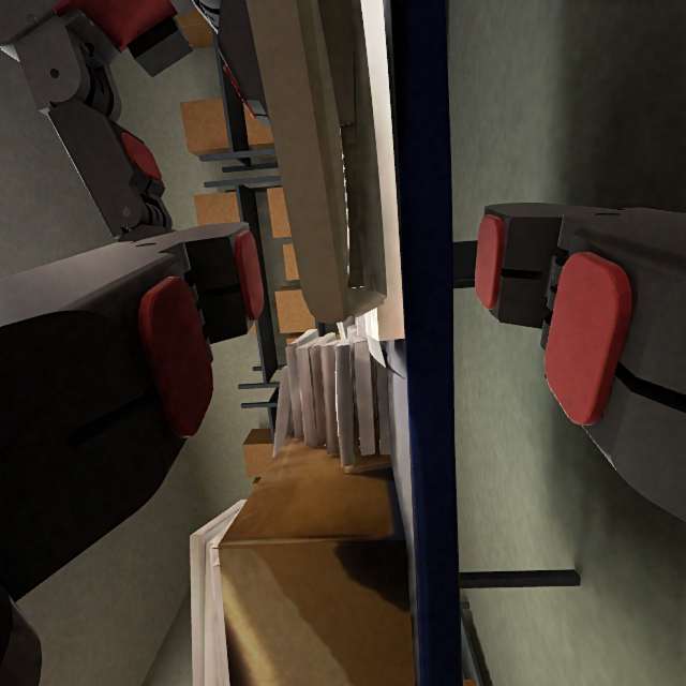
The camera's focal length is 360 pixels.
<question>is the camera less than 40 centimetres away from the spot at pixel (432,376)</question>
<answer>yes</answer>
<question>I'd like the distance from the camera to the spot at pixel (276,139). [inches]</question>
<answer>3.8 inches</answer>
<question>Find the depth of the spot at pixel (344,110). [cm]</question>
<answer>27.8 centimetres</answer>
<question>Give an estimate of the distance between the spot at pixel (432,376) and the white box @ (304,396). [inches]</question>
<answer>11.2 inches</answer>
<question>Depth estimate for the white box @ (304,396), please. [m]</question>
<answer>0.490 metres</answer>
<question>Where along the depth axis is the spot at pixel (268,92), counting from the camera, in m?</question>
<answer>0.096 metres</answer>
